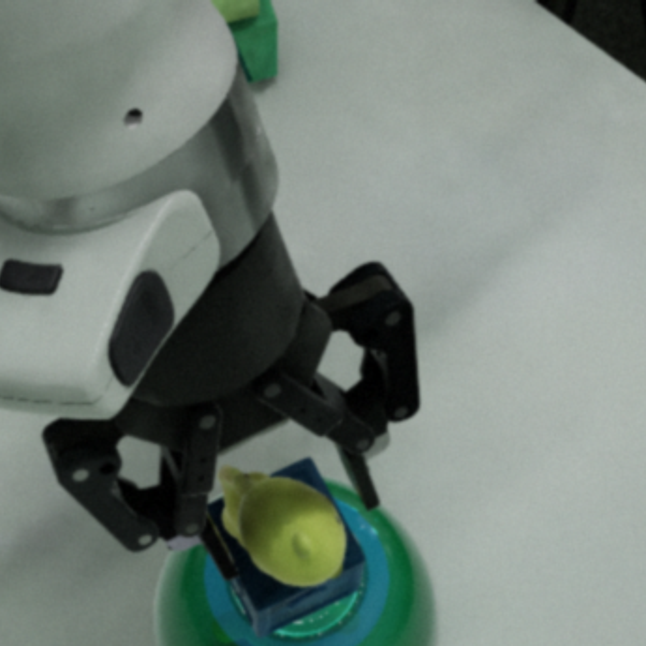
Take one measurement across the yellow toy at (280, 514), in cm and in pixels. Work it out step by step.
Physical size ≈ 4.0 cm
Edges: (268, 574), (289, 477)
Size in the image = sqrt((289 - 268)^2 + (574 - 477)^2) = 99 px
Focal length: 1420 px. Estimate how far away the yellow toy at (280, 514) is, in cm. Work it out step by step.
Distance from the camera = focal length * physical size / size in the image = 1420 * 4.0 / 99 = 57.4 cm
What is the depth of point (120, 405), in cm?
40.0
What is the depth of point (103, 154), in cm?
38.6
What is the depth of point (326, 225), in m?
0.840
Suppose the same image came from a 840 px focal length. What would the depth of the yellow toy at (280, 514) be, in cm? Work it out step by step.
Distance from the camera = focal length * physical size / size in the image = 840 * 4.0 / 99 = 33.9 cm
